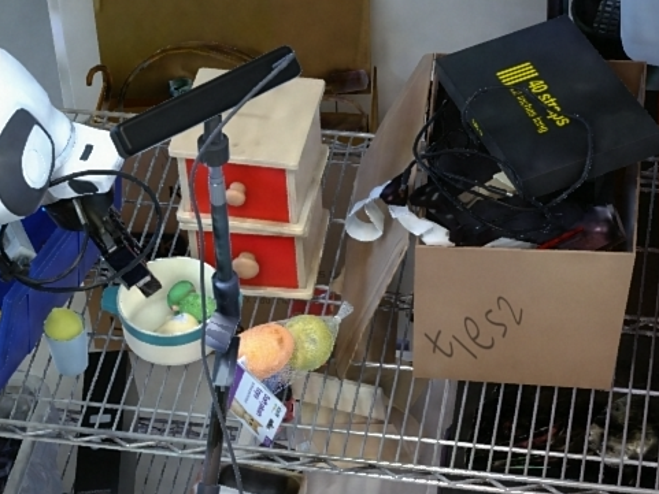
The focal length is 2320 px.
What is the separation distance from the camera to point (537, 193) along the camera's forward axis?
249.4cm

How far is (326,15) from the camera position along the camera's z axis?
3.578 m

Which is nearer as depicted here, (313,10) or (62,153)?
(62,153)

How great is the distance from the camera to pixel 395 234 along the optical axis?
2.555 metres

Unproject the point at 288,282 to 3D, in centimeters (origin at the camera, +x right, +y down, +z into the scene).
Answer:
(-4.8, 4.2, 272.7)

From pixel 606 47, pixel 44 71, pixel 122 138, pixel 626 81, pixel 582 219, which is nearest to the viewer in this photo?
pixel 122 138

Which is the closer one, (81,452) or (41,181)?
(41,181)

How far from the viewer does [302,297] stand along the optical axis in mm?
2732

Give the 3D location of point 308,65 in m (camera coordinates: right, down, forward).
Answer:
(-0.032, -0.284, 3.611)

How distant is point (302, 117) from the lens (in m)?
2.632

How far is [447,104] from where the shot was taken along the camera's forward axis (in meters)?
2.636

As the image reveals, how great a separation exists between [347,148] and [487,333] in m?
0.440

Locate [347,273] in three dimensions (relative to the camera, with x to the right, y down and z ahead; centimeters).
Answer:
(2.1, 3.1, 274.3)

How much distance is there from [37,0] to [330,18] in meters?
0.949

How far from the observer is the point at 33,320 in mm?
2658

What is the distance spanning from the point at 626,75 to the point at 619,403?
15.04 inches

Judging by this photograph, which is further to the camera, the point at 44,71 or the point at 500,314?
the point at 44,71

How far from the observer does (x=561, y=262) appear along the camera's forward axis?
2492 mm

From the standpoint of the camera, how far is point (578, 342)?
2.568 m

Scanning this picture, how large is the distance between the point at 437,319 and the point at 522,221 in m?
0.145

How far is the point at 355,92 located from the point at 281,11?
171 mm

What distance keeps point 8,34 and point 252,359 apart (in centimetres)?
189.6

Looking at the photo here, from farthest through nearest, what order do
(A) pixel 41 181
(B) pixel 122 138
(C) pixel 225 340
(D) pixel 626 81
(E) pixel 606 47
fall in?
(E) pixel 606 47 → (D) pixel 626 81 → (A) pixel 41 181 → (C) pixel 225 340 → (B) pixel 122 138
